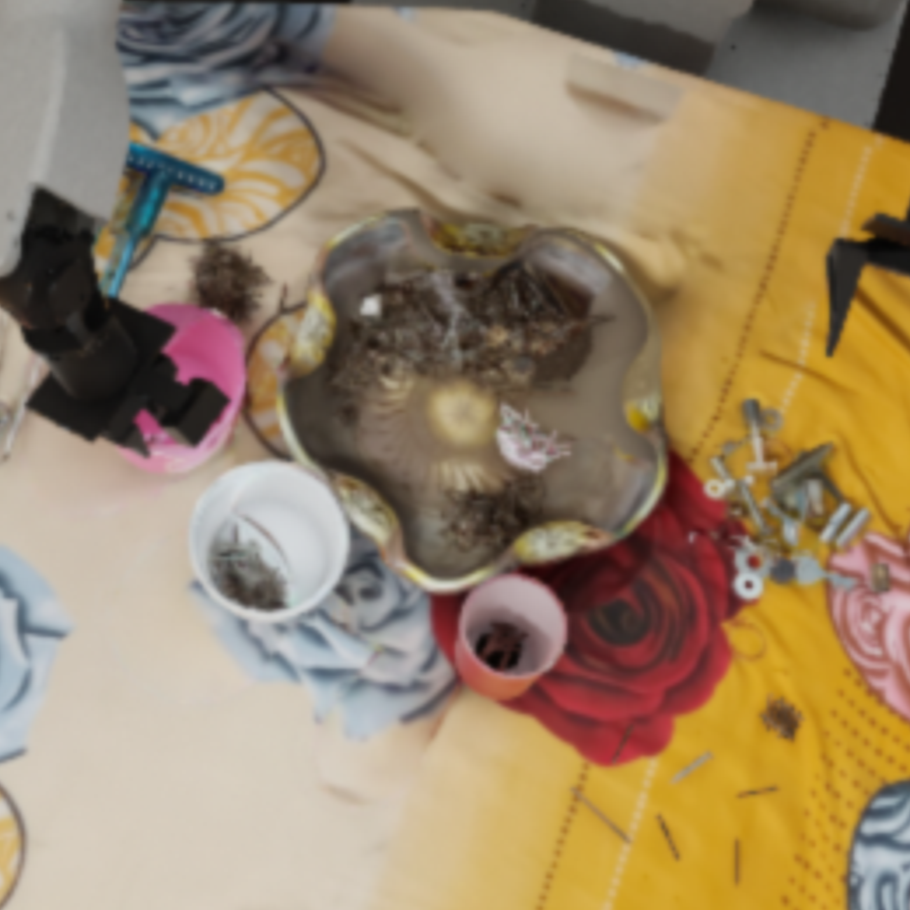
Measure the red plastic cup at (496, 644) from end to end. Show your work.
Real size ≈ 9.4 cm
Endpoints: (462, 679), (549, 591)
Size in pixels = √((549 − 462)² + (679 − 591)²) = 124 px
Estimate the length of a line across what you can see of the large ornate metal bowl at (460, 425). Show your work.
Real size ≈ 29.6 cm
Endpoints: (277, 415), (661, 377)
Size in pixels = √((661 − 277)² + (415 − 377)²) = 386 px
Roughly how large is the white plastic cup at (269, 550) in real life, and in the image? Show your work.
Real size ≈ 12.4 cm
Endpoints: (269, 462), (269, 623)
Size in pixels = 623 − 462 = 161 px
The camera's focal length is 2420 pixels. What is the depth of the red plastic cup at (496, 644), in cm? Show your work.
Depth = focal length × real size / size in pixels = 2420 × 9.4 / 124 = 183.5 cm
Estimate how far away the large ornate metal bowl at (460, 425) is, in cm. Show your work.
Depth = focal length × real size / size in pixels = 2420 × 29.6 / 386 = 185.6 cm
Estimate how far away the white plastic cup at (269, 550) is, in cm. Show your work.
Depth = focal length × real size / size in pixels = 2420 × 12.4 / 161 = 186.4 cm
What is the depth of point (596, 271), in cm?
188.3
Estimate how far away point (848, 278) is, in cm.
166.4
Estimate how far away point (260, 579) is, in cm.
180.9
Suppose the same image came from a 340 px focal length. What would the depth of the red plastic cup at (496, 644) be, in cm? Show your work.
Depth = focal length × real size / size in pixels = 340 × 9.4 / 124 = 25.8 cm
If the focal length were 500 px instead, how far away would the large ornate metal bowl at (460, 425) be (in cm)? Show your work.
Depth = focal length × real size / size in pixels = 500 × 29.6 / 386 = 38.3 cm
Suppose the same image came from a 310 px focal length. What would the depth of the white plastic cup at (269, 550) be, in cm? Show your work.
Depth = focal length × real size / size in pixels = 310 × 12.4 / 161 = 23.9 cm
